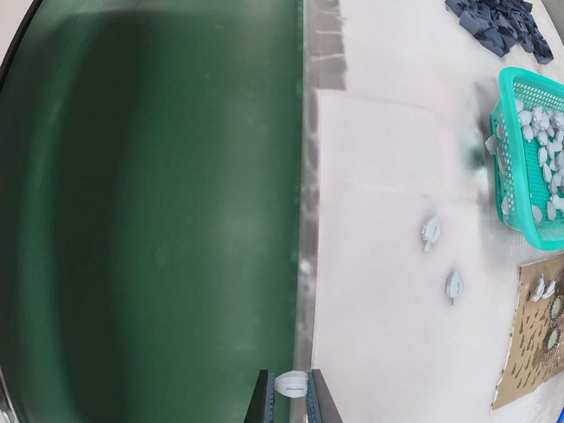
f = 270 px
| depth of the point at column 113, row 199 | 19.6 cm |
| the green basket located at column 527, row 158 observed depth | 19.3 cm |
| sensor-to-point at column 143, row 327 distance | 18.9 cm |
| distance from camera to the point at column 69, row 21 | 21.0 cm |
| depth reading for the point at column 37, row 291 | 18.9 cm |
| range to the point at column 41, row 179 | 19.7 cm |
